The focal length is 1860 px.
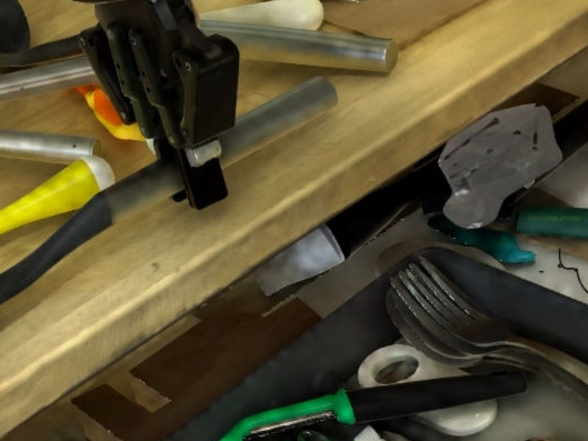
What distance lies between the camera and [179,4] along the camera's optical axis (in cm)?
95.5

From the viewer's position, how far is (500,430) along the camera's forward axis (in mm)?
1111

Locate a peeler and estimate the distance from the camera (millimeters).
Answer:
(506,382), 1120 millimeters

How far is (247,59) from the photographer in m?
1.169

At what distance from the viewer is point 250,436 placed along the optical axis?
1112mm

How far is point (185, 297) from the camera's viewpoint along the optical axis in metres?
0.990

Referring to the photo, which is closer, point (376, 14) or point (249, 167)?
point (249, 167)

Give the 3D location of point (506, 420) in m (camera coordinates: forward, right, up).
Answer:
(1.117, 0.127, -0.120)

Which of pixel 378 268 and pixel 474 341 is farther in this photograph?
pixel 378 268

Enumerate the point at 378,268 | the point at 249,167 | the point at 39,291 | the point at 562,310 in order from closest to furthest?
the point at 39,291, the point at 249,167, the point at 562,310, the point at 378,268

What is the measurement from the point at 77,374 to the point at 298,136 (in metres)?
0.209

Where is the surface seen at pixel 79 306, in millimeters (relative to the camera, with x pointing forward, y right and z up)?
(975, -112, -45)

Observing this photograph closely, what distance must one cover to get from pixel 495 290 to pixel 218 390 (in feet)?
0.608

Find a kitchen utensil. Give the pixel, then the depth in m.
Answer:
(131, 193), 0.992 m

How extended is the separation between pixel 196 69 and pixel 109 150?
18.7 centimetres

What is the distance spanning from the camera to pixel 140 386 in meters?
1.189

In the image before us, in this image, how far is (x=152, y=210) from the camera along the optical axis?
104.0cm

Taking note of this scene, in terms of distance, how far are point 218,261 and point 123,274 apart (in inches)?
2.01

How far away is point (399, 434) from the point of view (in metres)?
1.106
